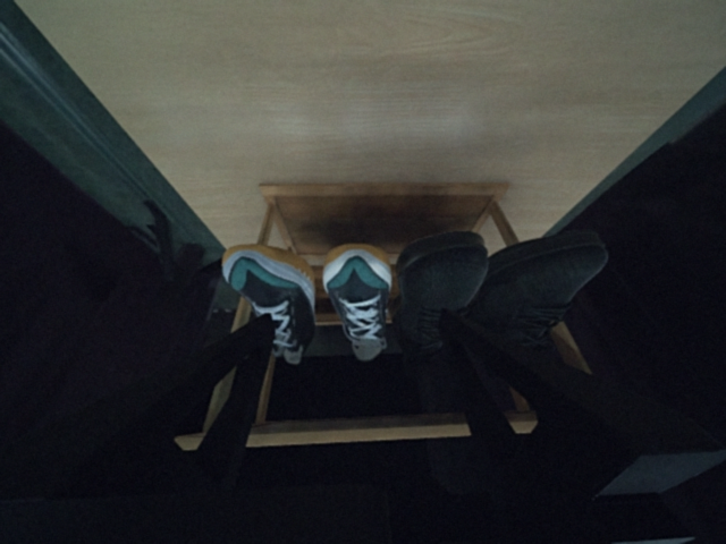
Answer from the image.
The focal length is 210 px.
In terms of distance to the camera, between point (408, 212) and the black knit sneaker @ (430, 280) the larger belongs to point (408, 212).
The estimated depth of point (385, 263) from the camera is twenty-two centimetres.
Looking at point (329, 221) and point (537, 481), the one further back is point (329, 221).
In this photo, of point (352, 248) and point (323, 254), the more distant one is point (323, 254).
